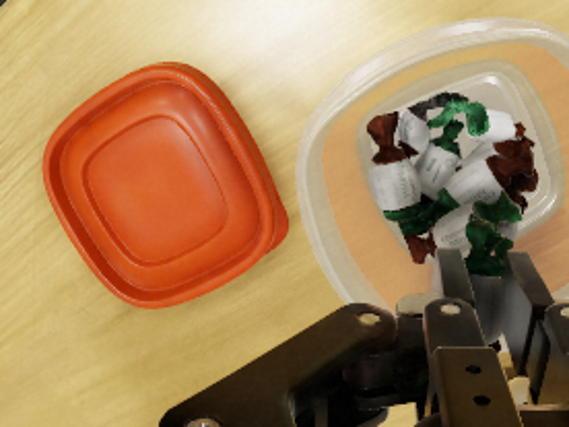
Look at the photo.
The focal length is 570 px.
Looking at this photo, what's the depth of the spot at (275, 324)? I need it in cm.
about 29.6 centimetres

distance the red lid at (145, 213) and the spot at (95, 168)
I need it in cm.
about 3.5 centimetres

From the camera, how far is the red lid at (145, 213)? I need it in cm.
about 28.2 centimetres

How much distance separates the camera from the wrapped mint at (442, 147)? I need it in cm.
about 23.4 centimetres

